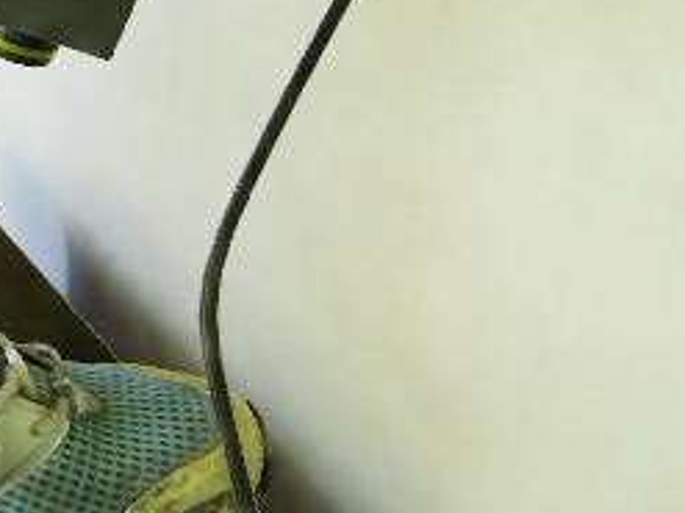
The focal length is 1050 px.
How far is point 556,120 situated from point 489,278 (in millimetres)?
66

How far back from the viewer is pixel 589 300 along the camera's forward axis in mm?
378

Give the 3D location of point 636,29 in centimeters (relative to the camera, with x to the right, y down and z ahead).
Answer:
(8.1, -6.5, 34.1)

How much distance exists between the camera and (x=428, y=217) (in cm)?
42.4

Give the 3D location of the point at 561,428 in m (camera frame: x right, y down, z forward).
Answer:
(0.074, 0.061, 0.400)

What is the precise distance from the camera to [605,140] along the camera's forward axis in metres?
0.36

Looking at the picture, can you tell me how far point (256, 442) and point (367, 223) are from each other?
122mm

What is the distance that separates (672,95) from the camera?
33.8 cm

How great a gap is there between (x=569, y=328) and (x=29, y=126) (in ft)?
1.39

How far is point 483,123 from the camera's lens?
392mm

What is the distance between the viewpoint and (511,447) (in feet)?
1.38

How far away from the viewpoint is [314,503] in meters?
0.53

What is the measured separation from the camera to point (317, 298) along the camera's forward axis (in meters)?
0.49

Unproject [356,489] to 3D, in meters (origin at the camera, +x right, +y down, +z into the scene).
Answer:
(0.005, 0.109, 0.503)

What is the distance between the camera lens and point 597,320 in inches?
14.85
